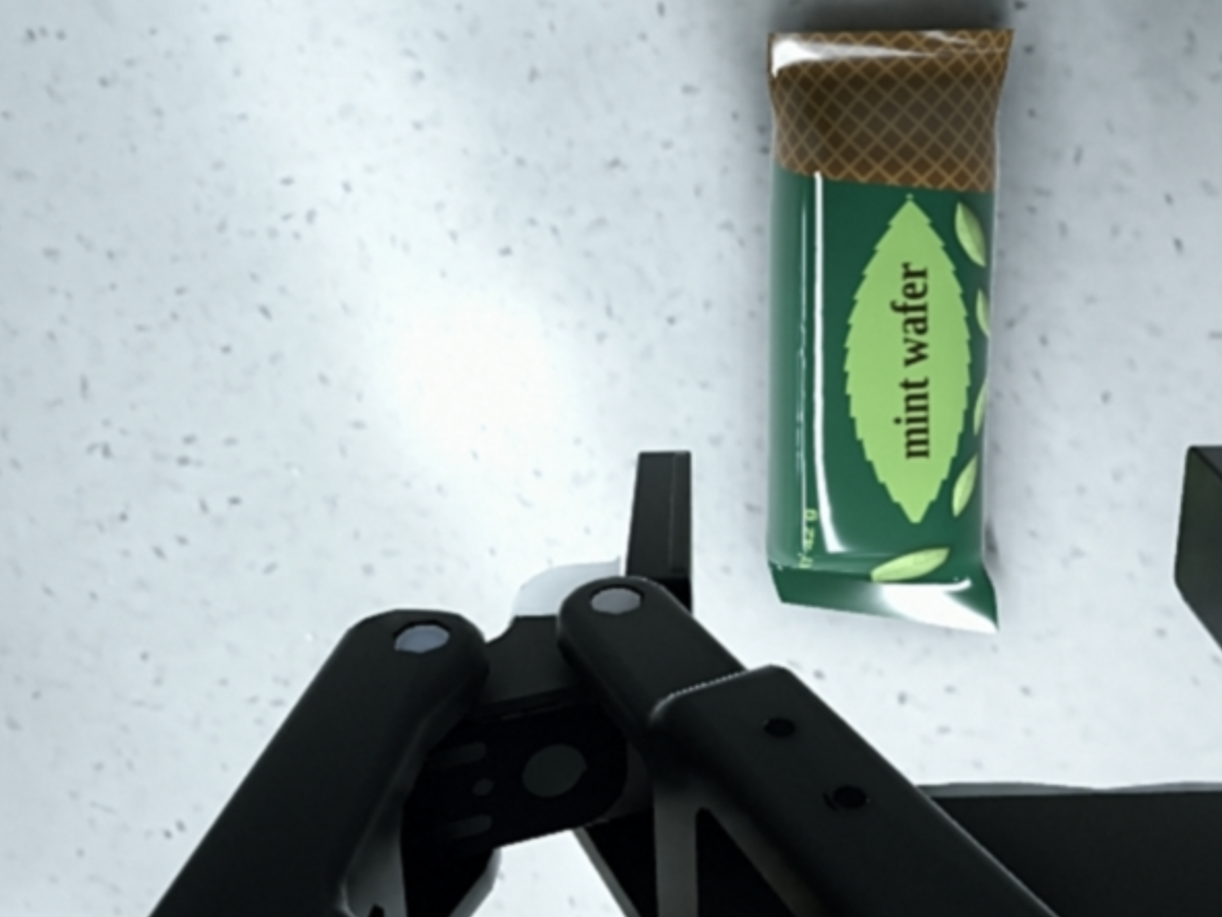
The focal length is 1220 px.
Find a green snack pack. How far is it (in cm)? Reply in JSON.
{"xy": [878, 504], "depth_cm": 24.3}
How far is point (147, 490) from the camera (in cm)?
27.0
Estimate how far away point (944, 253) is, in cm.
22.7
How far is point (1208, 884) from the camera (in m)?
0.085
